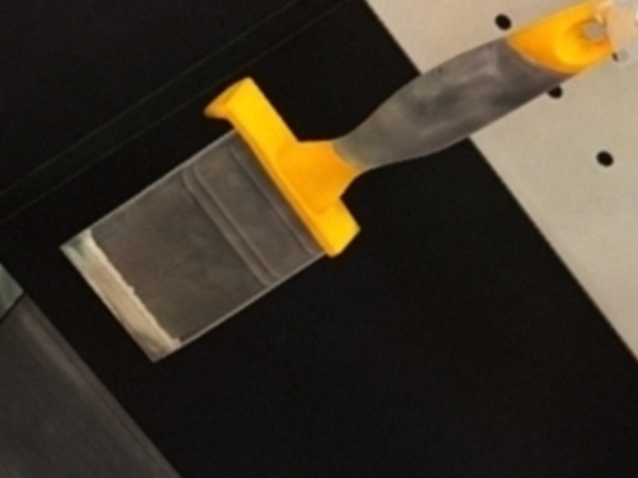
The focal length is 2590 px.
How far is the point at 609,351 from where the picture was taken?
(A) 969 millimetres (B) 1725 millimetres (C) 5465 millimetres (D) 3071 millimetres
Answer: A
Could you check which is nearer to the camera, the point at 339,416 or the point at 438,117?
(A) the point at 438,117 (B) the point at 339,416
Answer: A
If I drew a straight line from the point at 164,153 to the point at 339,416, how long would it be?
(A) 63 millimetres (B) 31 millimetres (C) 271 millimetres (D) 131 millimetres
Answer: D
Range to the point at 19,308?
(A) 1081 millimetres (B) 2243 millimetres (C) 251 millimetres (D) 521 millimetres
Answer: A
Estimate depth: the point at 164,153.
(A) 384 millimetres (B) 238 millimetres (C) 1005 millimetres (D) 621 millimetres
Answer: C
